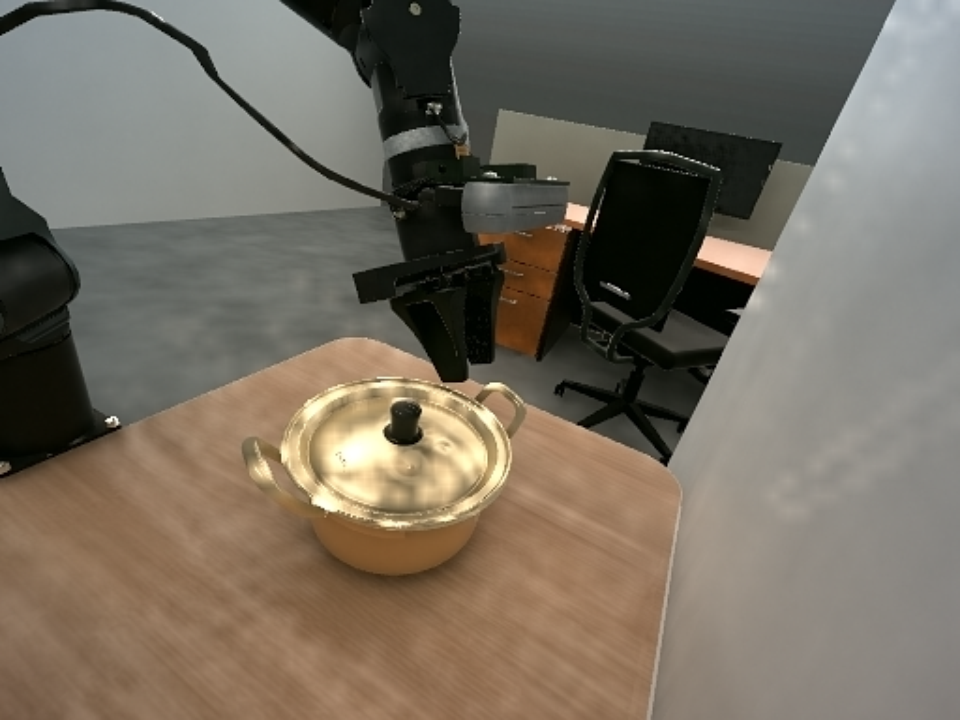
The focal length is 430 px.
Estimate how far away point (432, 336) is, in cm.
31.5
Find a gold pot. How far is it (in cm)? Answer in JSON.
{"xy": [370, 548], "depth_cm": 28.1}
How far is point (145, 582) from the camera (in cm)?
26.8
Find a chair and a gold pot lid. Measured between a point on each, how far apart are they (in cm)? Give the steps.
Chair: pixel (662, 250), depth ≈ 133.6 cm
Gold pot lid: pixel (449, 441), depth ≈ 32.4 cm
Gap across the image ≈ 70.8 cm
Depth gap = 133.6 - 32.4 = 101.2 cm
Distance = √(gap across the image² + depth gap²) = √(70.8² + 101.2²) = 123.5 cm
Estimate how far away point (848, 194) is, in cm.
29.4
